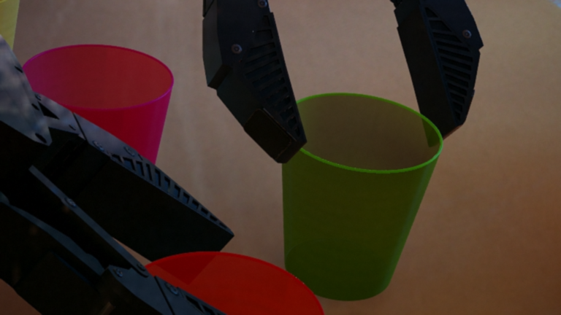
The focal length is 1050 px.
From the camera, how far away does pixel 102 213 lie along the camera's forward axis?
0.38m

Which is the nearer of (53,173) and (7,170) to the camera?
(7,170)

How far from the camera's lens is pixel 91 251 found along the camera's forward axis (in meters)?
0.29

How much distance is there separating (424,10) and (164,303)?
267 millimetres

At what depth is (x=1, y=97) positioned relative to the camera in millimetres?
273

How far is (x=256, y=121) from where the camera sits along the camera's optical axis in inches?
18.38

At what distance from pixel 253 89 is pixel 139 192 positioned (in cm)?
9.9

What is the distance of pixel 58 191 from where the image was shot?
0.29 meters

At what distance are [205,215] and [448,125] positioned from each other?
14.8 centimetres

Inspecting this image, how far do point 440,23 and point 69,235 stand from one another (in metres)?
0.27

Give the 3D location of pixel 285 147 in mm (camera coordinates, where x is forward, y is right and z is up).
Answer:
(467, 2, 4)

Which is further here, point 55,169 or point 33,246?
point 55,169

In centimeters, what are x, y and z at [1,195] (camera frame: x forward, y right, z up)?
(27.1, -7.2, -1.0)

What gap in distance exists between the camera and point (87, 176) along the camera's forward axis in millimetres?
369

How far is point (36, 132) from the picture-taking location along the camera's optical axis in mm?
271

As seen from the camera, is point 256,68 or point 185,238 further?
point 256,68

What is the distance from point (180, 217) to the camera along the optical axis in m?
0.39

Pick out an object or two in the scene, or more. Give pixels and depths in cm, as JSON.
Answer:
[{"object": "green plastic cup", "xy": [348, 254], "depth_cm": 48.9}]
